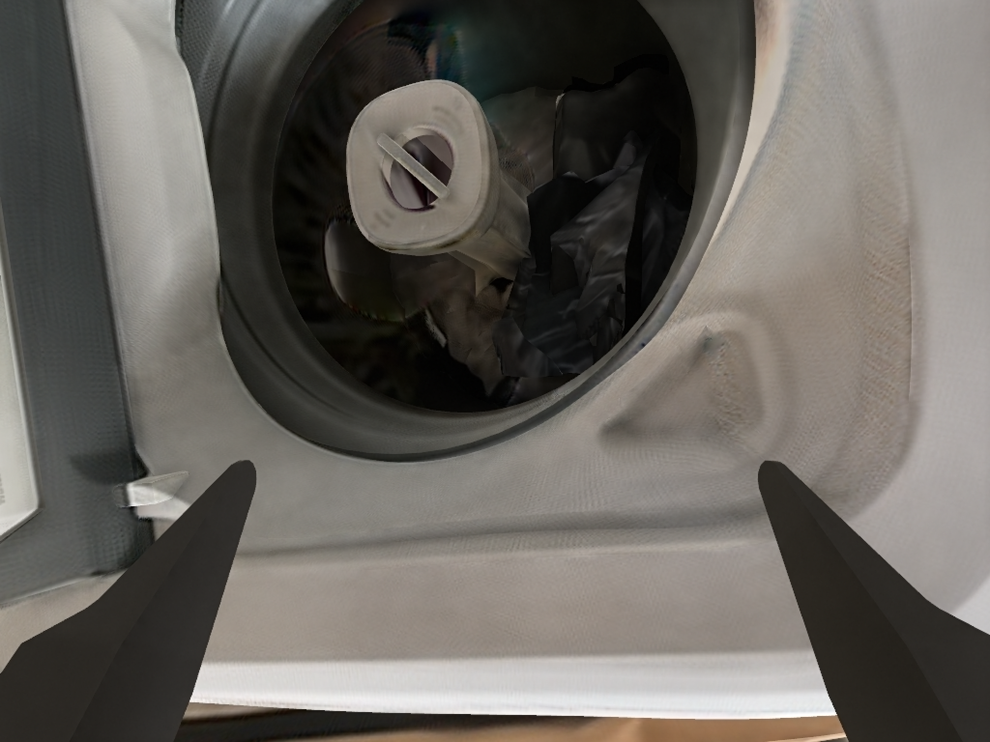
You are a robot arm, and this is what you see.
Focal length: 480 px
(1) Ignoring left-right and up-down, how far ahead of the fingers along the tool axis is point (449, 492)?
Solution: 68 mm
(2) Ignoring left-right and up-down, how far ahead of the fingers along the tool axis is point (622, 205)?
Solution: 385 mm
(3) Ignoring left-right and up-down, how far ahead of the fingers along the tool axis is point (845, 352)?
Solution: 73 mm
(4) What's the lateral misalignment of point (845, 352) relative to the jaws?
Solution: 128 mm to the right
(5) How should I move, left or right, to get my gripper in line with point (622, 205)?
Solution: right
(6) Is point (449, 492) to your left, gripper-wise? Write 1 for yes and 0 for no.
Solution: 1
